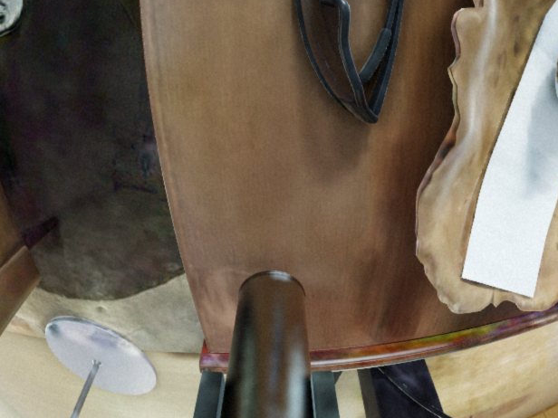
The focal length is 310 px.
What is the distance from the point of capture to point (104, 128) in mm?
556

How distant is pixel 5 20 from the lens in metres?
0.399

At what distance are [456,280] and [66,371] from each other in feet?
4.886

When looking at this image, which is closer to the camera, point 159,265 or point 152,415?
point 159,265

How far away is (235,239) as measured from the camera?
19.9cm

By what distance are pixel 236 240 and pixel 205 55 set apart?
11.4 cm

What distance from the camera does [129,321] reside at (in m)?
0.813

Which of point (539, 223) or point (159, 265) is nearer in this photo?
point (539, 223)

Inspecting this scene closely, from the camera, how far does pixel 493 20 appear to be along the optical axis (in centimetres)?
10.7

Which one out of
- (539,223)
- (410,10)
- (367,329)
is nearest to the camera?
(410,10)

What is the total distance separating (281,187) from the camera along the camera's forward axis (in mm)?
183

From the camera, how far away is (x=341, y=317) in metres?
0.234

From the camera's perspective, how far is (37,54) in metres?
0.470

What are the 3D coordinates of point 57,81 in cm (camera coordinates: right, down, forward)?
(-46.6, -26.8, 50.3)

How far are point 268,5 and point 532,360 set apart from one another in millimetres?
1786

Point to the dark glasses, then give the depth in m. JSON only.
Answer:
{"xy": [327, 23], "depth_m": 0.115}

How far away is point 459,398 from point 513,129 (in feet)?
5.129

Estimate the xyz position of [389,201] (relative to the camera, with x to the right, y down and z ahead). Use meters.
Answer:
(0.070, -0.005, 0.188)
